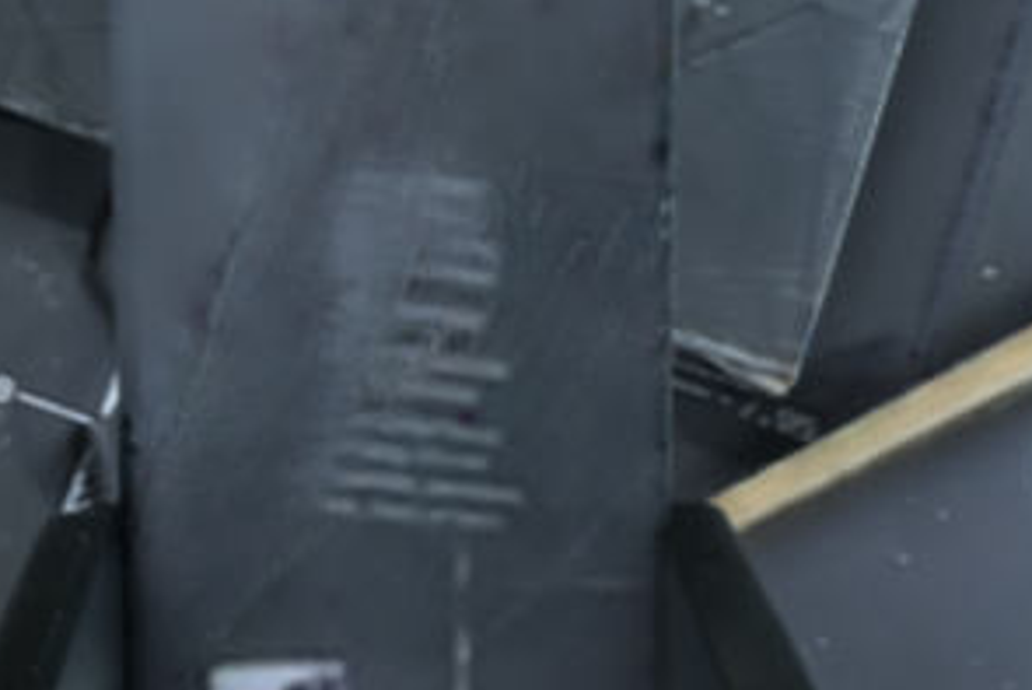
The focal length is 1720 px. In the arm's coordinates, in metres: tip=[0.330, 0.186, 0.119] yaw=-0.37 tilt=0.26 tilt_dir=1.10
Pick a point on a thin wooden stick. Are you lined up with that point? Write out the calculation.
Thin wooden stick: pixel (1023, 373)
Spot straight below the gripper: (349, 502)
Offset right in the picture ~ 0.084 m
Offset up in the picture ~ 0.016 m
Picture right, in the arm's axes = (cos(yaw), sin(yaw)) = (cos(-0.37), sin(-0.37)) = (0.932, -0.362)
Picture up, in the arm's axes = (-sin(yaw), cos(yaw)) = (0.362, 0.932)
Move = offset right * picture right + offset up * picture up = 0.084 * (0.932, -0.362) + 0.016 * (0.362, 0.932) = (0.084, -0.015) m
Goal = tip + move = (0.330, 0.186) + (0.084, -0.015) = (0.414, 0.171) m
Distance to move = sqrt(0.084**2 + (-0.015)**2) = 0.085 m
Lined up (within 0.02 m)? 0.085 >= 0.02, so no
